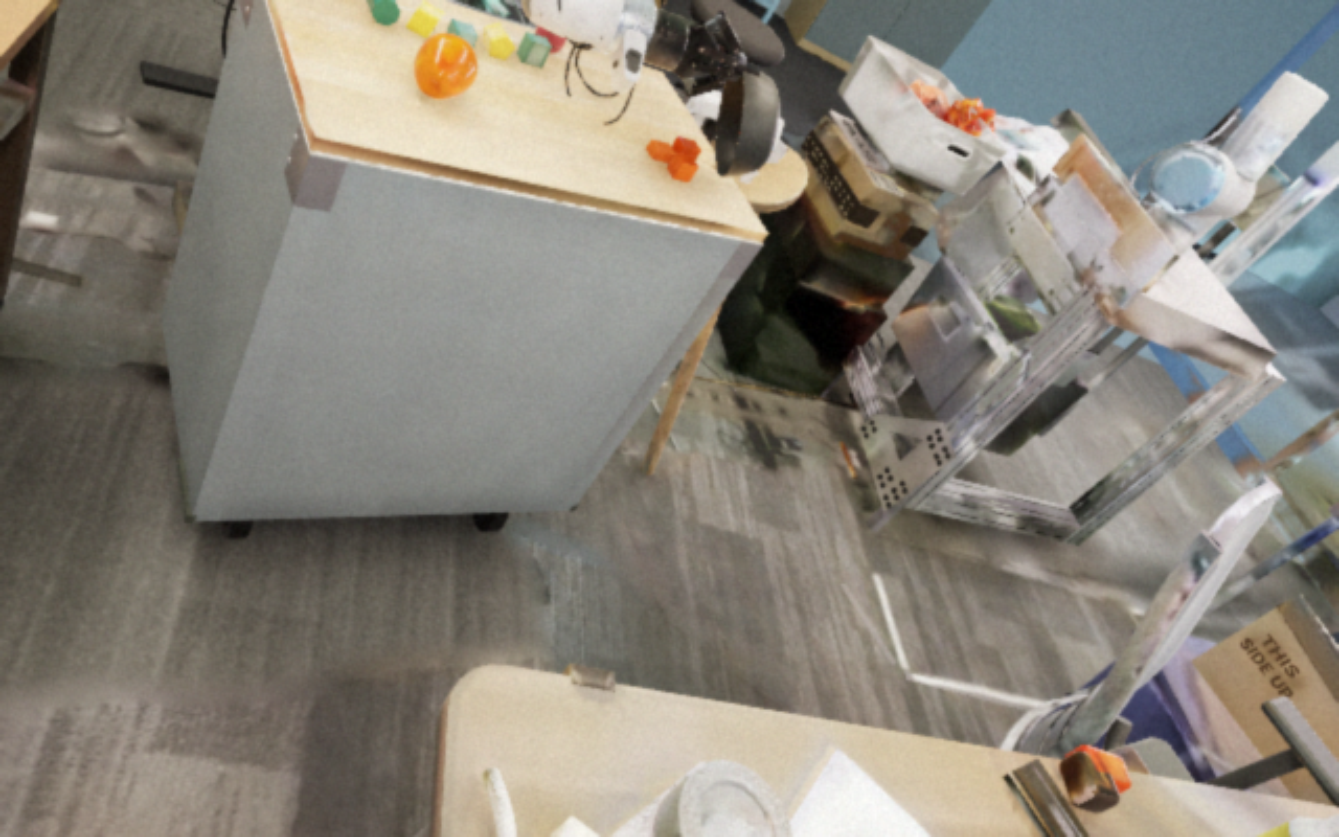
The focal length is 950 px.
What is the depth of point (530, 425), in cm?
165.7
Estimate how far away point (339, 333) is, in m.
1.317
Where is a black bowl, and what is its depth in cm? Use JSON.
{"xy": [754, 97], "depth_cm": 138.7}
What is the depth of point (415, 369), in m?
1.431
